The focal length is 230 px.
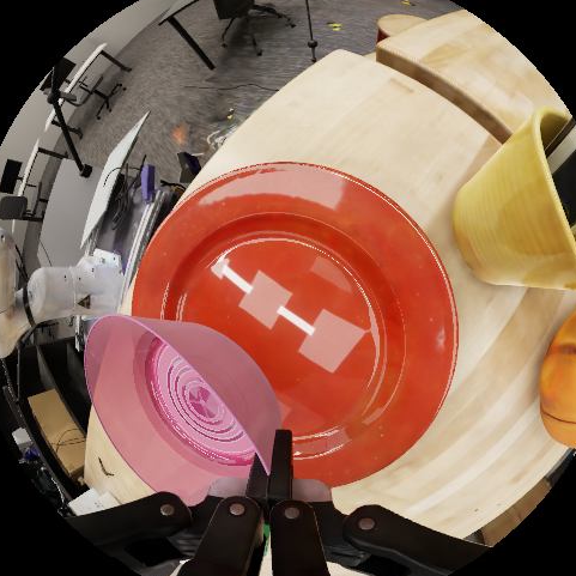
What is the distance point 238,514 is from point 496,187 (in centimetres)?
15.6

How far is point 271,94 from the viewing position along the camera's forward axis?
112.3 centimetres

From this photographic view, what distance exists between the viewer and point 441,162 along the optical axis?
0.415 ft

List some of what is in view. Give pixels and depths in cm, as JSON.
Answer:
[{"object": "pink bowl", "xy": [193, 418], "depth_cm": 11.8}]

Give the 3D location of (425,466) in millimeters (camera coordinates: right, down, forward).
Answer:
(124, 163, 131)

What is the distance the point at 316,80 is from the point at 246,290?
0.678 ft

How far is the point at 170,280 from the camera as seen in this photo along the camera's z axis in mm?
169

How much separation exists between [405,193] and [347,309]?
3.69 inches

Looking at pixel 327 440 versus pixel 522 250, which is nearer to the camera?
pixel 522 250

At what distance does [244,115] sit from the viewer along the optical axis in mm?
1176

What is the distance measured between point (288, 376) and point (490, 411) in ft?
0.603

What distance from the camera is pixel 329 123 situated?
0.148m

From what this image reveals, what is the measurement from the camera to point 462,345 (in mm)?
127

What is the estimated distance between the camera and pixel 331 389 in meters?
0.149

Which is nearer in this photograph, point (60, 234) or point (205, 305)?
point (205, 305)

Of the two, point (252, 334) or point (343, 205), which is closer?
point (343, 205)

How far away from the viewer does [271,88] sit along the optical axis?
1.121 meters

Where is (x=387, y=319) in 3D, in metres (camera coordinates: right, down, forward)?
(0.064, 0.020, 0.135)
